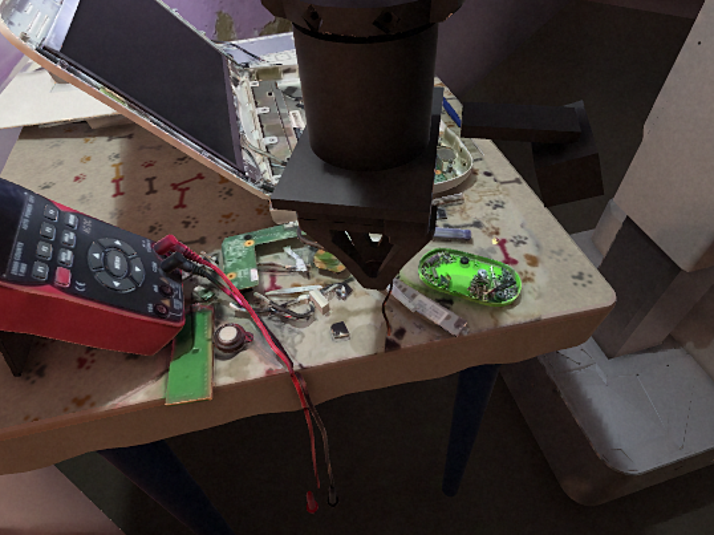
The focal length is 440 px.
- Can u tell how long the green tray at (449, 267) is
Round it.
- 0.08 m
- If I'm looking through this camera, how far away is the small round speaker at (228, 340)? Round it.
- 0.30 m
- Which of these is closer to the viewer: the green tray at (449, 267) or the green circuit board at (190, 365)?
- the green circuit board
